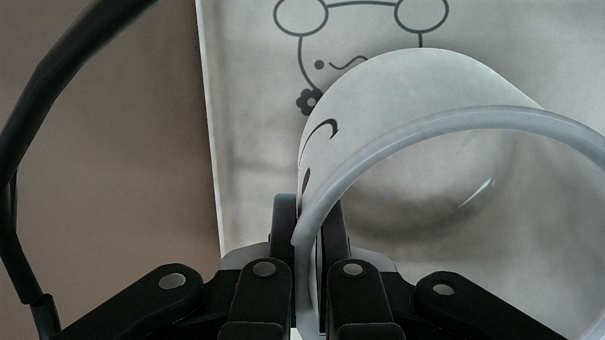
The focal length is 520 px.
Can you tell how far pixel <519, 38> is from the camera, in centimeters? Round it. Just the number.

20

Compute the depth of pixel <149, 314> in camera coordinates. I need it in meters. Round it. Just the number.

0.10

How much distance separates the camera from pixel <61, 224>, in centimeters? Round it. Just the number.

23

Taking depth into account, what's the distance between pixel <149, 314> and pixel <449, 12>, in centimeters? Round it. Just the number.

15

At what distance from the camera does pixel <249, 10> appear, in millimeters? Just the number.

191

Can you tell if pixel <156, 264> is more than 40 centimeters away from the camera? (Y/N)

N

